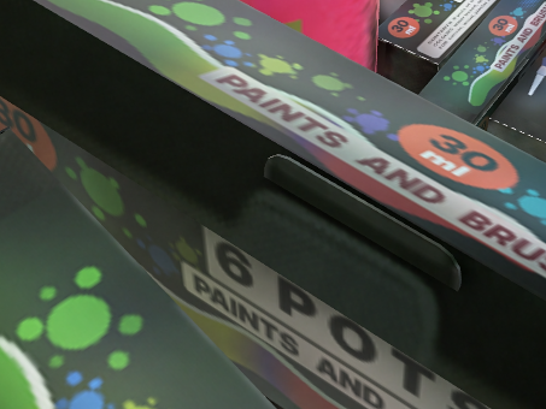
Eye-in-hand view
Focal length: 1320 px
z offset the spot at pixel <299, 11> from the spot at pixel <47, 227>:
41.5 cm.
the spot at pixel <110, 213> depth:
20.0 cm.
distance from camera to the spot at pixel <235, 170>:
16.8 cm.
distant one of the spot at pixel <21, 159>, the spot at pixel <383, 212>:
The spot at pixel <21, 159>.
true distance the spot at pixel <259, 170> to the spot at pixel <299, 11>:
42.9 cm.
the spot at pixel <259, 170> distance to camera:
16.7 cm.
